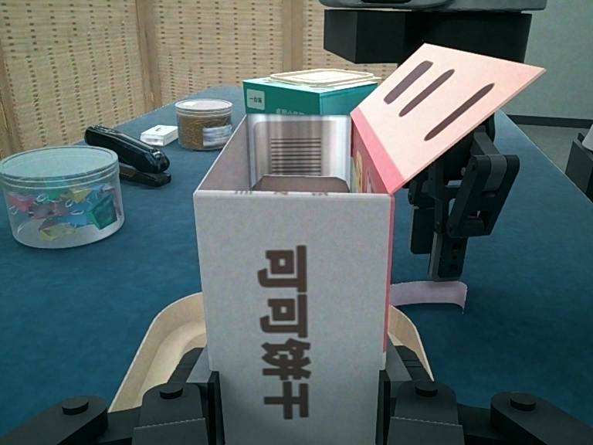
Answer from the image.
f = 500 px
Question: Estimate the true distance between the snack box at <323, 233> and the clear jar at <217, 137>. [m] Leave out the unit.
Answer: 0.657

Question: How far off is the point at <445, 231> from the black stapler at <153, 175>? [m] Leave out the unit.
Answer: 0.385

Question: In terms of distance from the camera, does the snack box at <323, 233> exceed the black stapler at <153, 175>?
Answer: No.

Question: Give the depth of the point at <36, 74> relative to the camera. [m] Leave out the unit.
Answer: 1.250

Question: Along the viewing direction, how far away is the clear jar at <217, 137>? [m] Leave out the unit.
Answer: 0.740

